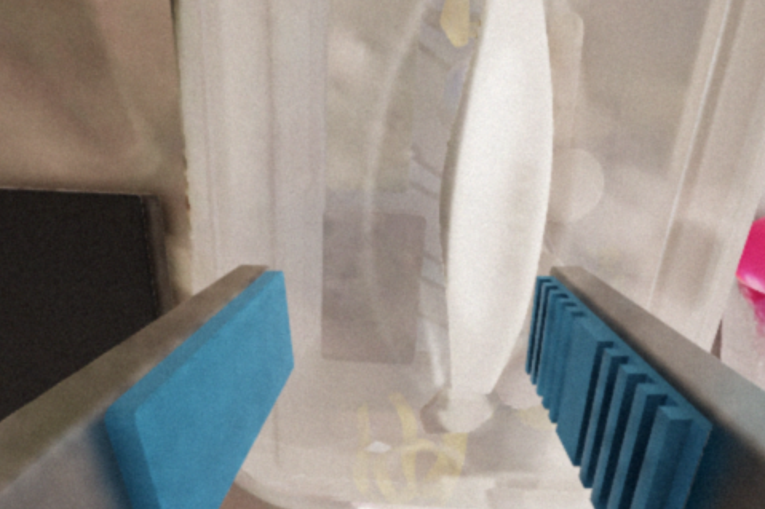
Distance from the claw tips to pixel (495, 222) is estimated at 57 mm.
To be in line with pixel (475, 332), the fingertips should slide 21 mm to the right.
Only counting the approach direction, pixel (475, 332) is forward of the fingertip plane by 48 mm.
